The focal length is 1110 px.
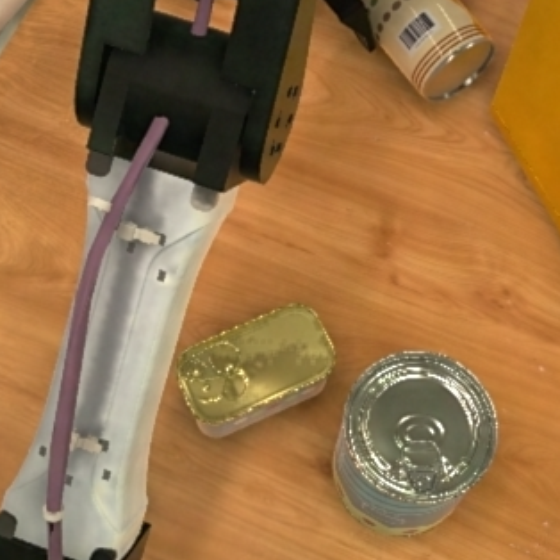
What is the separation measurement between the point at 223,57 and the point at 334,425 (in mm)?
324

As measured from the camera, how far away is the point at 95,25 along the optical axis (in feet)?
1.57

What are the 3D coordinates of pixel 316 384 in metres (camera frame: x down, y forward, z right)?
(0.066, 0.711, 0.023)

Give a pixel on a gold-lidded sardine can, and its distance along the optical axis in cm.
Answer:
[263,368], 70.3 cm

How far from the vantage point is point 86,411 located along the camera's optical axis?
527 mm

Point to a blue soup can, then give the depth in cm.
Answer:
[391, 459], 62.3 cm

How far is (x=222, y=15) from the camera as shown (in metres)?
0.86

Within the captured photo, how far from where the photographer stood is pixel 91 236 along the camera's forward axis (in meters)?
0.51

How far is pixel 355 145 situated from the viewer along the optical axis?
0.82 metres

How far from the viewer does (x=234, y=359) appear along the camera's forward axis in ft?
2.31

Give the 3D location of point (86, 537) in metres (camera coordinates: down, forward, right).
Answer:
(0.123, 0.540, -0.092)

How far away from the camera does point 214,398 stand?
69.5cm

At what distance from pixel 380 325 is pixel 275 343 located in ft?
0.30

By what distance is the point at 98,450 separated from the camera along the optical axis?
52.2cm

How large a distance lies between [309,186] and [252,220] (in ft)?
0.16
